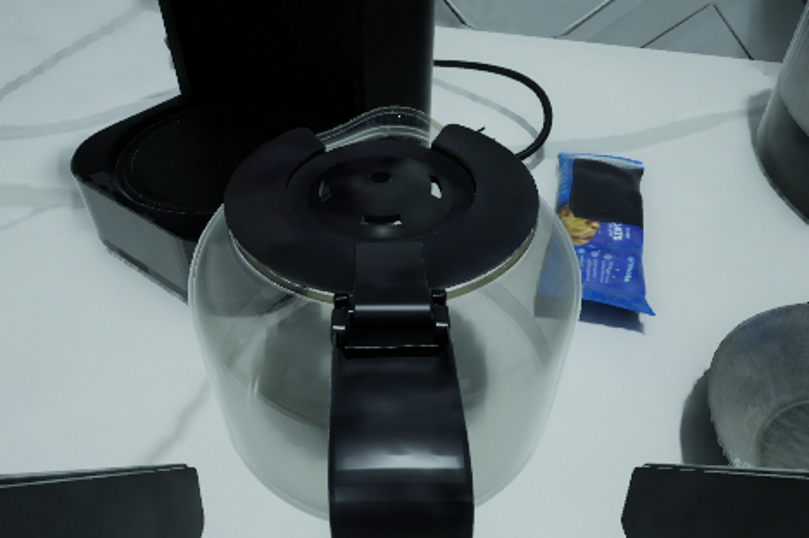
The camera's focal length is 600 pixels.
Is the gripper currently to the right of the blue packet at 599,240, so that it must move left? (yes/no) No.
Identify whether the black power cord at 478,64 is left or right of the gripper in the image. Pretty sure it's right.
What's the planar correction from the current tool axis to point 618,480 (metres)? To line the gripper up with point 618,480 in its own frame, it should move 0.08 m to the right and 0.09 m down.
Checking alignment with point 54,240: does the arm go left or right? Left, I think.
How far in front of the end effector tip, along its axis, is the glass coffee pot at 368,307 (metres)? Roughly 0.05 m.
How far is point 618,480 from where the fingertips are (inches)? About 6 in straight-line.
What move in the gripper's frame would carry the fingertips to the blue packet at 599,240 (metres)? It's 0.11 m to the right, 0.05 m down and 0.21 m forward.
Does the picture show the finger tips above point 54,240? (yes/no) No.
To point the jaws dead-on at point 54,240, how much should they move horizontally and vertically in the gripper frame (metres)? The alignment correction needed for point 54,240 in the gripper frame is 0.18 m to the left and 0.06 m down.
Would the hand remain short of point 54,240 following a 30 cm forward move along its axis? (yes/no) No.
